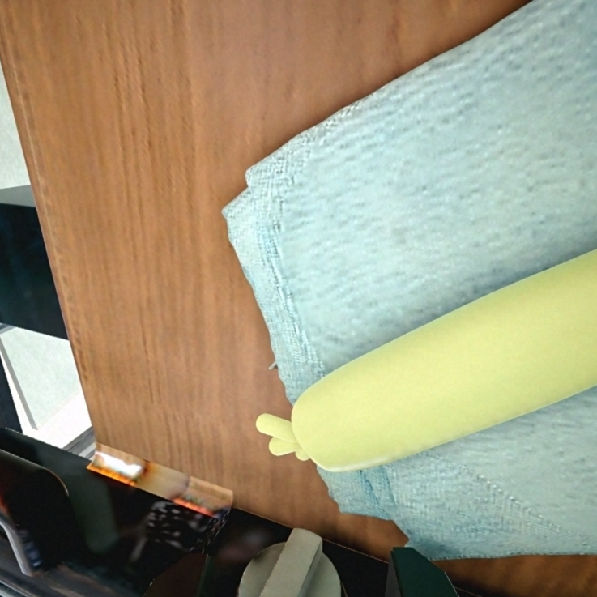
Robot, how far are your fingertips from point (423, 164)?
Close to 9.9 centimetres.
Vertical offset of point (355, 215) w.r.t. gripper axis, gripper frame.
A correction of 8.7 centimetres up.
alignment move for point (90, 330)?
The offset is 7.0 centimetres left and 4.3 centimetres up.
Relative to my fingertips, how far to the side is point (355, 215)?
Something like 1.1 centimetres right.
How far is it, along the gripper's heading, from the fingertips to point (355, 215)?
Point (355, 215) is 1.1 centimetres ahead.
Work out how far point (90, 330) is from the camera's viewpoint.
It's about 14.0 centimetres away.
